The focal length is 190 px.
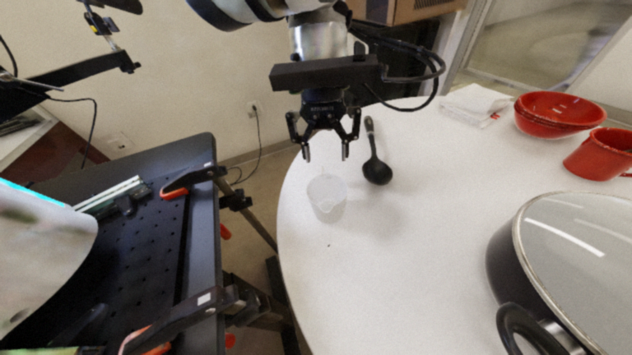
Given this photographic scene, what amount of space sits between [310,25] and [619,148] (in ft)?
2.231

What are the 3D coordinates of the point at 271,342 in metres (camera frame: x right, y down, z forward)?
(-0.200, 0.750, 0.849)

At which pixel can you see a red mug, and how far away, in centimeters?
(590,159), 38.7 centimeters

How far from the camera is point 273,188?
1462 millimetres

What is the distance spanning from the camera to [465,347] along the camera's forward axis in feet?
0.852

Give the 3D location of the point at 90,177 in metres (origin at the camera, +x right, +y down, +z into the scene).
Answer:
(-0.463, 0.001, 0.384)

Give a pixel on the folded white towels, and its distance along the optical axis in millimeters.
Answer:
(481, 101), 565 millimeters

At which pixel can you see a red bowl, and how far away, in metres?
[544, 131], 0.468 metres

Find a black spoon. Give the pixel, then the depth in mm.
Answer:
(374, 165), 493 mm

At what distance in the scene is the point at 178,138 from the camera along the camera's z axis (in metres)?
1.359

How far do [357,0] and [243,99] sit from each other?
0.915 m

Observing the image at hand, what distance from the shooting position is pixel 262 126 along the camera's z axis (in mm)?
1544

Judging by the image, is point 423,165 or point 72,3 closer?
point 423,165

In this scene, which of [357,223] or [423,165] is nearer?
[357,223]

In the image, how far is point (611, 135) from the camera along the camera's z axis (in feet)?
1.291

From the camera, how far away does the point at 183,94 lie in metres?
1.194

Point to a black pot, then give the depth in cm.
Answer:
[514, 304], 20.9 cm

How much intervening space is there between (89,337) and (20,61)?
1.519 m

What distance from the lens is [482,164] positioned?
467 millimetres

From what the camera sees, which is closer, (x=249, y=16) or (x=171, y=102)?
(x=249, y=16)

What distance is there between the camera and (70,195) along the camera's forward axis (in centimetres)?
35.4

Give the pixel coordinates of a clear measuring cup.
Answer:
(325,196)

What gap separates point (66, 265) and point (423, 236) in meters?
0.503
